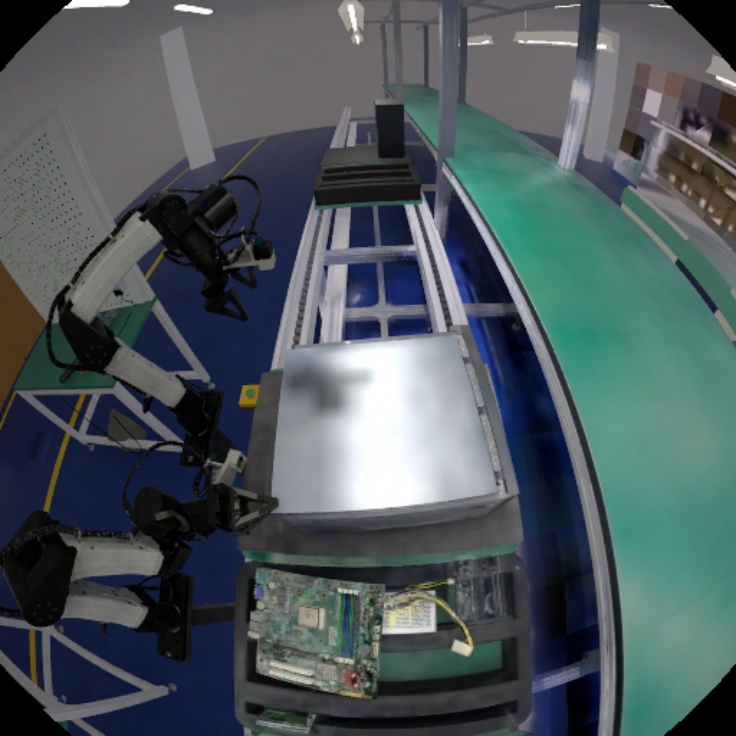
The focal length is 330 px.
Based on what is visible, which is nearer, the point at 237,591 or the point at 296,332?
the point at 237,591

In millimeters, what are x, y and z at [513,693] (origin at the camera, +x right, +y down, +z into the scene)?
(281, 626, 352)

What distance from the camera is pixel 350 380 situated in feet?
1.979

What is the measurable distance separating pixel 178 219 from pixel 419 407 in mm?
505

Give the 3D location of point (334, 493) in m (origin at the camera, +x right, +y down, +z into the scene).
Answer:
(-0.052, 0.192, 0.470)

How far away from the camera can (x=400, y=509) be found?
460mm

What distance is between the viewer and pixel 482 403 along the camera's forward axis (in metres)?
0.563

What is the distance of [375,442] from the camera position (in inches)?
20.53

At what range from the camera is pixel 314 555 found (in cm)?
56.4

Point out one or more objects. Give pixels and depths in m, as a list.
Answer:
- grey case side panel (378, 401): 0.570 m
- silver computer case (334, 522): 0.482 m
- silver power supply (404, 617): 0.457 m
- green motherboard (335, 654): 0.423 m

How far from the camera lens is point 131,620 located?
311 millimetres

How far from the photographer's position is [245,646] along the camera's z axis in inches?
17.55

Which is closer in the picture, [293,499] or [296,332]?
[293,499]

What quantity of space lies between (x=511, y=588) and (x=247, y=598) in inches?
20.85

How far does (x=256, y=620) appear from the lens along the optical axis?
451 millimetres

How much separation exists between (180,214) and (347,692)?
85.6 centimetres

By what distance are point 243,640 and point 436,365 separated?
0.683 meters

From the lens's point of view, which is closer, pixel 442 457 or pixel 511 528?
pixel 442 457
